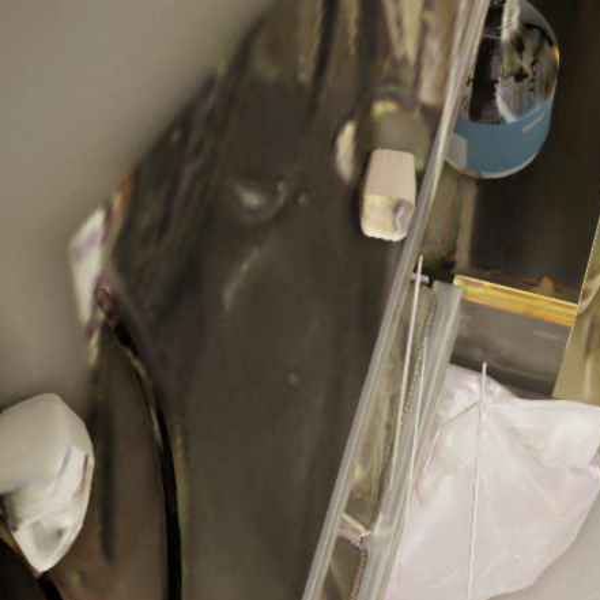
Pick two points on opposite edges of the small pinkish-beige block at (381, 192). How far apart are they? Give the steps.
True size: about 2.3 cm
Endpoints: (362, 189), (414, 198)
Size in pixels = sqrt((414 - 362)^2 + (198 - 189)^2) = 53 px
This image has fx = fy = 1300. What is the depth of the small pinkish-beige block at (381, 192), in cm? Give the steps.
Depth = focal length * true size / size in pixels = 1300 * 2.3 / 53 = 56.4 cm
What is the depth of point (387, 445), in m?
0.829
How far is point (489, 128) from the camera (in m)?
0.795
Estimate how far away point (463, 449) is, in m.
0.880
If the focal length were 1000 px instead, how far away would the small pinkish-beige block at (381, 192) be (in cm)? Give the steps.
Depth = focal length * true size / size in pixels = 1000 * 2.3 / 53 = 43.4 cm
